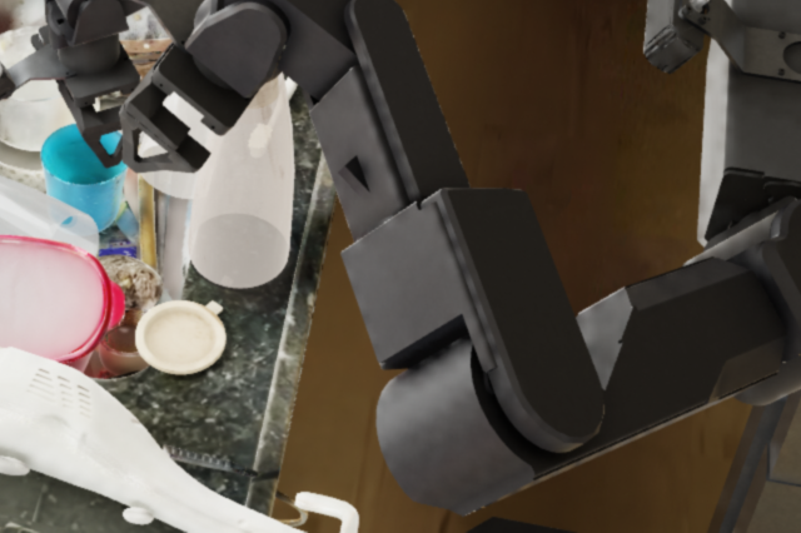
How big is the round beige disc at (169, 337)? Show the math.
Physical size ≈ 7.7 cm
Edge pixels: (135, 337), (224, 337)
Apparent size = 224 - 135 = 89 px
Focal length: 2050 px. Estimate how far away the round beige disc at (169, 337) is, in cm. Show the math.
Depth = focal length × physical size / apparent size = 2050 × 7.7 / 89 = 177.4 cm
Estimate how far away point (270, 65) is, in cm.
133.4
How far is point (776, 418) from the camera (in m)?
1.941
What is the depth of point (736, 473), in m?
2.036
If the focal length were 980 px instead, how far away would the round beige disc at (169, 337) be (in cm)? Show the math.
Depth = focal length × physical size / apparent size = 980 × 7.7 / 89 = 84.8 cm
